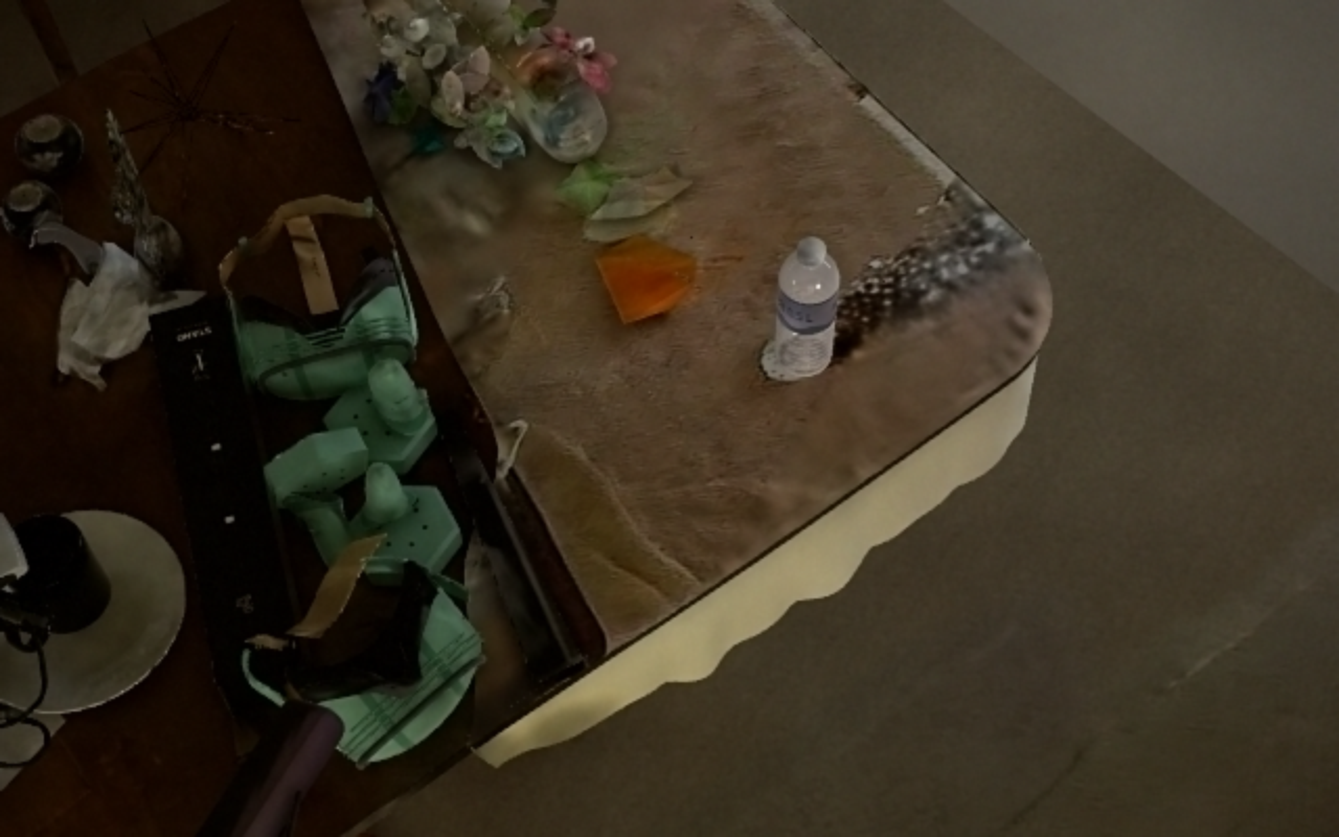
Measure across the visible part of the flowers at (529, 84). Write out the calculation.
Physical size ≈ 23.9 cm
Edges: (405, 84), (613, 84)
Size in pixels = 613 - 405 = 208 px
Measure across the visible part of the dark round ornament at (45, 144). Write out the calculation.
Physical size ≈ 7.4 cm
Edges: (15, 144), (83, 144)
Size in pixels = 83 - 15 = 68 px
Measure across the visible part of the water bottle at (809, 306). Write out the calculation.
Physical size ≈ 6.1 cm
Edges: (776, 304), (836, 308)
Size in pixels = √((836 - 776)² + (308 - 304)²) = 60 px
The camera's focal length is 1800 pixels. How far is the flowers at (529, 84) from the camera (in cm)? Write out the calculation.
Depth = focal length × physical size / size in pixels = 1800 × 23.9 / 208 = 206.8 cm
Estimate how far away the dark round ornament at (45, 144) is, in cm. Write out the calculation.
Depth = focal length × physical size / size in pixels = 1800 × 7.4 / 68 = 195.9 cm
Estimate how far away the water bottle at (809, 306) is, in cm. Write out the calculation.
Depth = focal length × physical size / size in pixels = 1800 × 6.1 / 60 = 183.0 cm
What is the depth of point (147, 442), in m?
1.91
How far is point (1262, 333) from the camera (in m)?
2.90
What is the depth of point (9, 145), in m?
2.13
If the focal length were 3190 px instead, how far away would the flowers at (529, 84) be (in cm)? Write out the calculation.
Depth = focal length × physical size / size in pixels = 3190 × 23.9 / 208 = 366.5 cm
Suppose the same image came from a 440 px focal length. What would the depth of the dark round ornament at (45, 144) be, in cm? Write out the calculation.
Depth = focal length × physical size / size in pixels = 440 × 7.4 / 68 = 47.9 cm
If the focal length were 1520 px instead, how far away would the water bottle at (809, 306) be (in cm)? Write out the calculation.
Depth = focal length × physical size / size in pixels = 1520 × 6.1 / 60 = 154.5 cm
